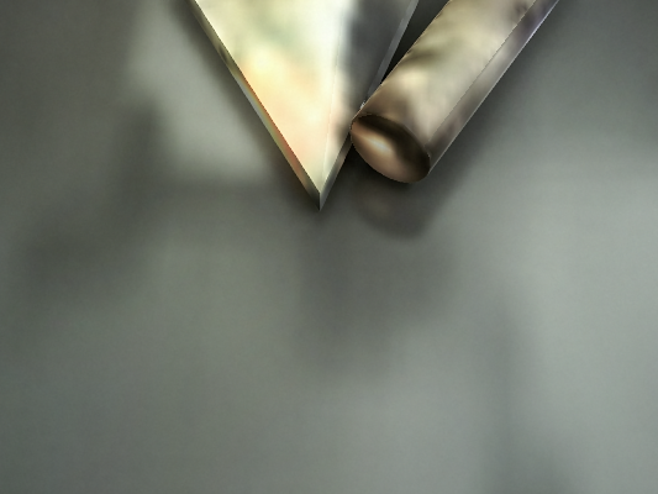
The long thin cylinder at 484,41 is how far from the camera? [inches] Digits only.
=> 14.0
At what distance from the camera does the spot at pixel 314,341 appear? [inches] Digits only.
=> 13.0
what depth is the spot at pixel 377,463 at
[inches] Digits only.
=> 12.3
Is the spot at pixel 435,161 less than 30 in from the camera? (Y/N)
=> Y
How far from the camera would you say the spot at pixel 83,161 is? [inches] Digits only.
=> 14.3
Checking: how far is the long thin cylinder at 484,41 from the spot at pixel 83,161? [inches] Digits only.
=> 4.3
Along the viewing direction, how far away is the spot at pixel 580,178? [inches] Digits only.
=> 14.2
